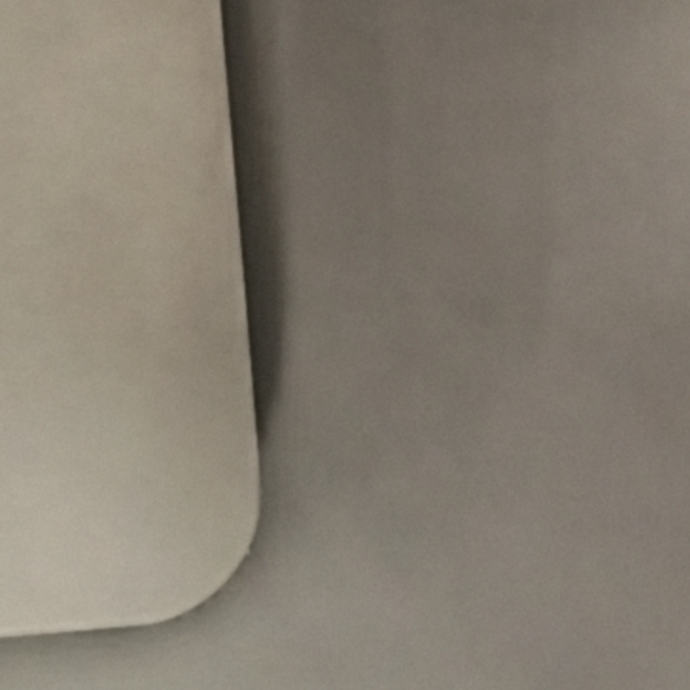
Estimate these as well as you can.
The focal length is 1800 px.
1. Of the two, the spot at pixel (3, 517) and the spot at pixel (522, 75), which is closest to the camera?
spot at pixel (3, 517)
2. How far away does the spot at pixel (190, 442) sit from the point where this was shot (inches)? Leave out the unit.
7.8
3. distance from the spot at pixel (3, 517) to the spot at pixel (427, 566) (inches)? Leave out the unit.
2.2
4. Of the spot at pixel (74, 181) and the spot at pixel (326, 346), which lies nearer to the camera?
spot at pixel (74, 181)
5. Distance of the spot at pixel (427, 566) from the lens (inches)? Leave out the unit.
8.9
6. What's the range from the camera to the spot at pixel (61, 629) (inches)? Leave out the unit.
7.9
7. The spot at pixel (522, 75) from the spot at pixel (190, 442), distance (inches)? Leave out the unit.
2.6
